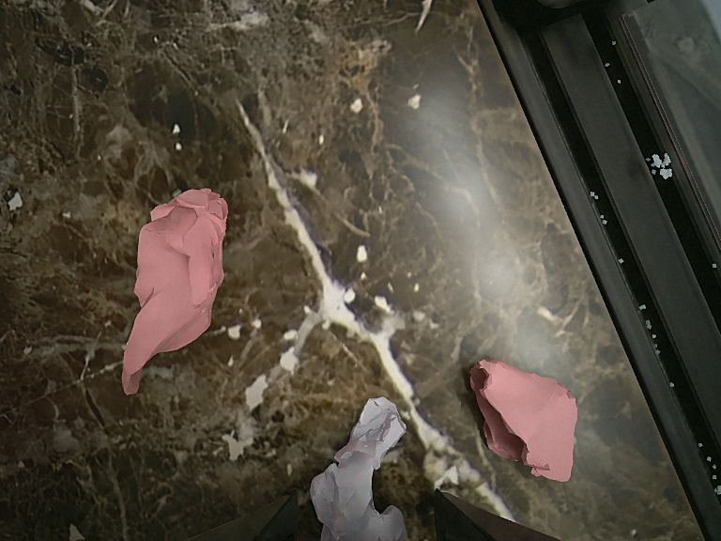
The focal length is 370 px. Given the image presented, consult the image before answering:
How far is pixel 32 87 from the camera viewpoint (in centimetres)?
16.8

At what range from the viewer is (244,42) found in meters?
0.17

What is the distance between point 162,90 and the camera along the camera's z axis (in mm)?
168

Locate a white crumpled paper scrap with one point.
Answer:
(328, 491)

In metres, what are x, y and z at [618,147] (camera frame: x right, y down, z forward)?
(0.115, -0.055, 0.165)

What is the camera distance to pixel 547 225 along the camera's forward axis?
0.17m

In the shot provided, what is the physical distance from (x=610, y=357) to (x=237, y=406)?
166 millimetres

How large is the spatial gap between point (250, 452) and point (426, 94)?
17.7 cm

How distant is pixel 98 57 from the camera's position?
0.17 meters

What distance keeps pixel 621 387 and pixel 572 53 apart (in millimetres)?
150

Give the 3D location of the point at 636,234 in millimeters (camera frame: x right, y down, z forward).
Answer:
(122, -16, 164)

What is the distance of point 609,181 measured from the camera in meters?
0.17

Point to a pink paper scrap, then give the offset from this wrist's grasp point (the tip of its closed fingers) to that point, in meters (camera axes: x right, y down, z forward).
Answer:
(516, 399), offset (0.057, -0.048, -0.007)

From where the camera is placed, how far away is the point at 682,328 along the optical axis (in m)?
0.16

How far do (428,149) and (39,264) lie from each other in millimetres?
181

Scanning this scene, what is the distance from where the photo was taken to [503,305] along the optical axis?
0.540 ft
